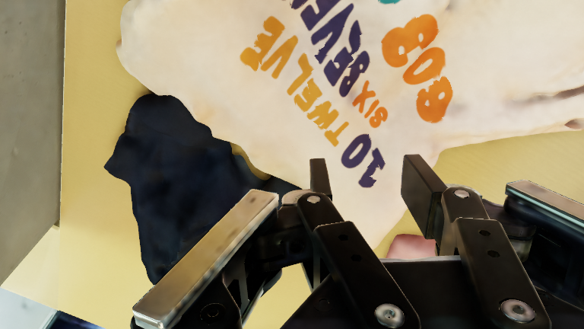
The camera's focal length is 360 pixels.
the surface at <16, 59> left-right relation to gripper ... left
the surface at <374, 30> horizontal side vs hand ... right
jaw tip to the surface at <371, 139> distance ... 18 centimeters
